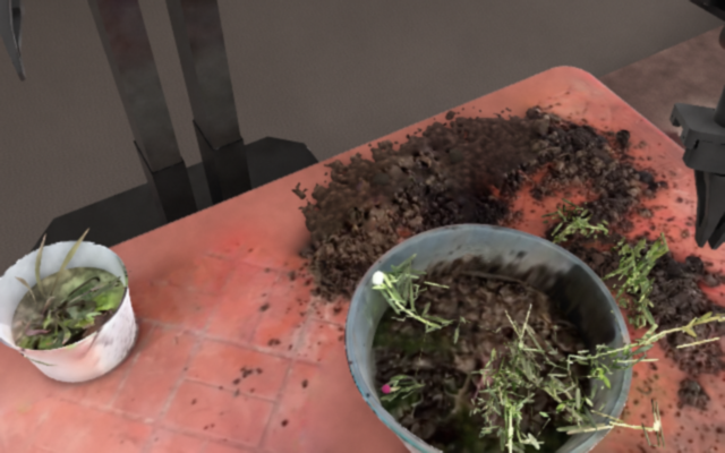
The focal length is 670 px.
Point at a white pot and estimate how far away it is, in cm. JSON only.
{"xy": [47, 258], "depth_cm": 63.4}
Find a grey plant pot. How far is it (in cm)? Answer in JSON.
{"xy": [511, 262], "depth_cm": 61.1}
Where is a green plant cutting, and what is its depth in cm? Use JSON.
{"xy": [578, 222], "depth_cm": 71.1}
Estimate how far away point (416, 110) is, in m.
1.96
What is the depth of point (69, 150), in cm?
183.7
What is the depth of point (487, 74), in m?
2.07
